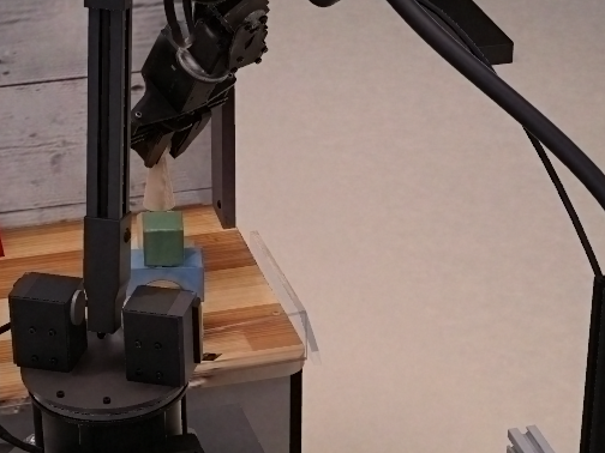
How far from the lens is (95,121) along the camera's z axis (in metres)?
1.176

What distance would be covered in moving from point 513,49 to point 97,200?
2149 mm

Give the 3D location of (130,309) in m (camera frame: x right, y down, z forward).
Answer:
(-0.098, 0.047, 1.191)

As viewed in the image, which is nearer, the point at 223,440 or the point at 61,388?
the point at 61,388

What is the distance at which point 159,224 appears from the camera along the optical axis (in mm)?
1449

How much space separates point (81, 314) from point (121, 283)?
0.115 feet

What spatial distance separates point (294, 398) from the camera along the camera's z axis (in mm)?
1498

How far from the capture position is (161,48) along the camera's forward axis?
148.5cm

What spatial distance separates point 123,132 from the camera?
1179 millimetres

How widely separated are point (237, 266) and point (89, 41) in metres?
0.445

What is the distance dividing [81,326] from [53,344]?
0.024 metres

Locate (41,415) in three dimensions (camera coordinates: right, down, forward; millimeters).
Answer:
(-153, 111, 1229)

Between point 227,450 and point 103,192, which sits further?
point 227,450

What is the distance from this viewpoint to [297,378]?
1.490 m

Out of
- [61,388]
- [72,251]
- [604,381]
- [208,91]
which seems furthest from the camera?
[72,251]

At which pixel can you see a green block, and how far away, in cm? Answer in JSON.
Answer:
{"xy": [157, 224], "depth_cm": 144.9}

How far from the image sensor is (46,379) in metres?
1.214

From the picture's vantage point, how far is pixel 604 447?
3.776 ft
